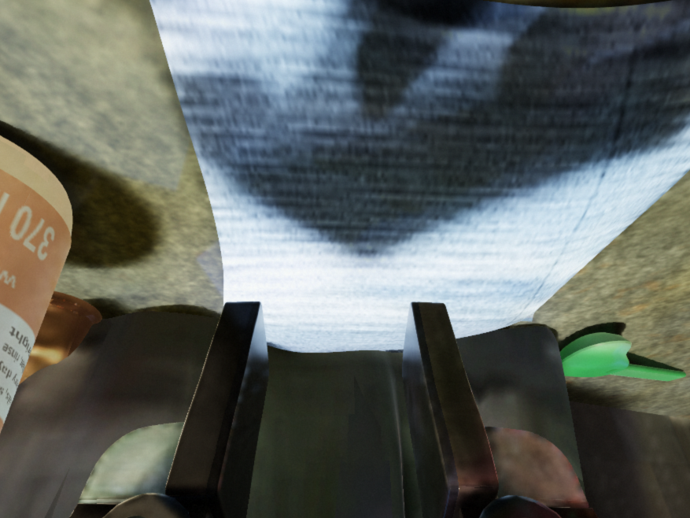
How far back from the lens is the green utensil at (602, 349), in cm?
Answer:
about 26.7 cm
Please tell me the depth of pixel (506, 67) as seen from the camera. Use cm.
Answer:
about 11.4 cm
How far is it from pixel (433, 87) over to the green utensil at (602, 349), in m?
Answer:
about 0.220 m
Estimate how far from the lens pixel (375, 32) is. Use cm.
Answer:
about 10.6 cm
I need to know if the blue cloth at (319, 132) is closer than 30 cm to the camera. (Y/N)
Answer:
Y
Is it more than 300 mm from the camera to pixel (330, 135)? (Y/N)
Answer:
N
